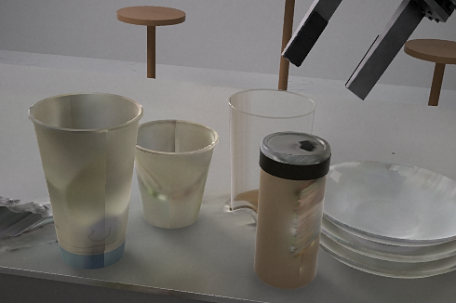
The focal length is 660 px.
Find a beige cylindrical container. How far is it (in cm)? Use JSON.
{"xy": [288, 221], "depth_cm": 53.0}
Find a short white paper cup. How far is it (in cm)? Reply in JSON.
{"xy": [175, 146], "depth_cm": 67.7}
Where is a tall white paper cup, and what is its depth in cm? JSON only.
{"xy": [106, 128], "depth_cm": 50.6}
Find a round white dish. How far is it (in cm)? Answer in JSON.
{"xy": [421, 217], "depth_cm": 61.4}
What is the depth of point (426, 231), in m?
0.59
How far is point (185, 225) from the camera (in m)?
0.65
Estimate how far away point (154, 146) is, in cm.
66.9
